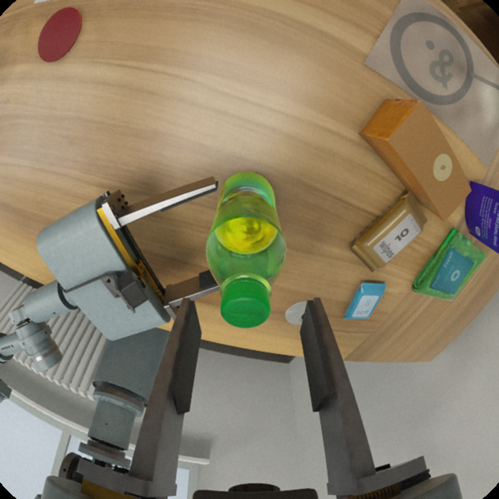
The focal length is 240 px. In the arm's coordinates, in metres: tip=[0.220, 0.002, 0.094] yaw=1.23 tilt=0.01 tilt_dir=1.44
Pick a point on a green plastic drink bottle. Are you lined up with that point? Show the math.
Green plastic drink bottle: at (242, 204)
Going straight down, the gripper lands at: (251, 313)
Offset right in the picture ≈ -0.006 m
Offset up in the picture ≈ 0.030 m
Picture right, in the arm's axes = (cos(yaw), sin(yaw)) = (cos(1.23), sin(1.23)) = (0.334, 0.942)
Picture up, in the arm's axes = (-sin(yaw), cos(yaw)) = (-0.942, 0.334)
Move = offset right × picture right + offset up × picture up = -0.006 × (0.334, 0.942) + 0.030 × (-0.942, 0.334) = (-0.030, 0.004) m
Target = tip + move = (0.220, 0.002) + (-0.030, 0.004) = (0.190, 0.006) m
Length of the move = √((-0.030)² + 0.004²) = 0.030 m
Lined up (within 0.02 m)? 0.030 ≥ 0.02, so no
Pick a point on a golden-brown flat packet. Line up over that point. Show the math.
Golden-brown flat packet: at (386, 243)
Going straight down, the gripper lands at: (251, 313)
Offset right in the picture ≈ 0.200 m
Offset up in the picture ≈ -0.056 m (measured parallel to the ground, though from here the point appears above the landing spot)
Picture right, in the arm's axes = (cos(yaw), sin(yaw)) = (cos(1.23), sin(1.23)) = (0.334, 0.942)
Picture up, in the arm's axes = (-sin(yaw), cos(yaw)) = (-0.942, 0.334)
Move = offset right × picture right + offset up × picture up = 0.200 × (0.334, 0.942) + (-0.056) × (-0.942, 0.334) = (0.120, 0.170) m
Target = tip + move = (0.220, 0.002) + (0.120, 0.170) = (0.340, 0.172) m
Length of the move = √(0.120² + 0.170²) = 0.208 m
Lined up before moving (within 0.02 m)? 0.208 ≥ 0.02, so no
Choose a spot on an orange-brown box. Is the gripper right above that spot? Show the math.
Orange-brown box: at (391, 129)
Going straight down, the gripper lands at: (251, 313)
Offset right in the picture ≈ 0.142 m
Offset up in the picture ≈ 0.101 m
Picture right, in the arm's axes = (cos(yaw), sin(yaw)) = (cos(1.23), sin(1.23)) = (0.334, 0.942)
Picture up, in the arm's axes = (-sin(yaw), cos(yaw)) = (-0.942, 0.334)
Move = offset right × picture right + offset up × picture up = 0.142 × (0.334, 0.942) + 0.101 × (-0.942, 0.334) = (-0.048, 0.167) m
Target = tip + move = (0.220, 0.002) + (-0.048, 0.167) = (0.172, 0.169) m
Length of the move = √((-0.048)² + 0.167²) = 0.174 m
Lined up (within 0.02 m)? 0.174 ≥ 0.02, so no
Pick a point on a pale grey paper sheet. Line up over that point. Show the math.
Pale grey paper sheet: at (406, 56)
Going straight down, the gripper lands at: (251, 313)
Offset right in the picture ≈ 0.202 m
Offset up in the picture ≈ 0.212 m
Picture right, in the arm's axes = (cos(yaw), sin(yaw)) = (cos(1.23), sin(1.23)) = (0.334, 0.942)
Picture up, in the arm's axes = (-sin(yaw), cos(yaw)) = (-0.942, 0.334)
Move = offset right × picture right + offset up × picture up = 0.202 × (0.334, 0.942) + 0.212 × (-0.942, 0.334) = (-0.132, 0.261) m
Target = tip + move = (0.220, 0.002) + (-0.132, 0.261) = (0.088, 0.263) m
Length of the move = √((-0.132)² + 0.261²) = 0.292 m
Lined up before moving (within 0.02 m)? 0.292 ≥ 0.02, so no
